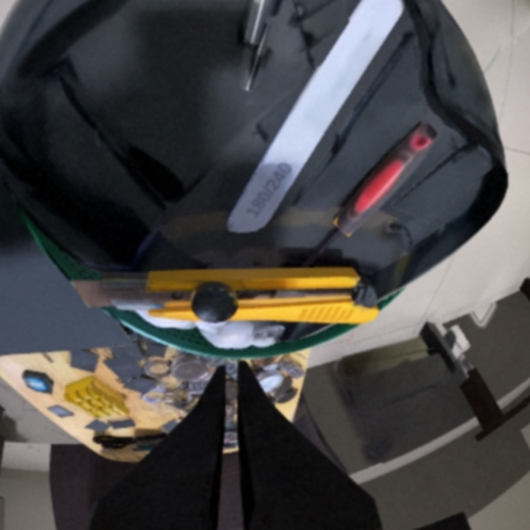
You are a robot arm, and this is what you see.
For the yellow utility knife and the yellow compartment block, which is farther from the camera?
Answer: The yellow compartment block is the farther one.
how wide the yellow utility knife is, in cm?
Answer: 2.9cm or so.
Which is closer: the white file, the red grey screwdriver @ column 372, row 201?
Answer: Should be the white file.
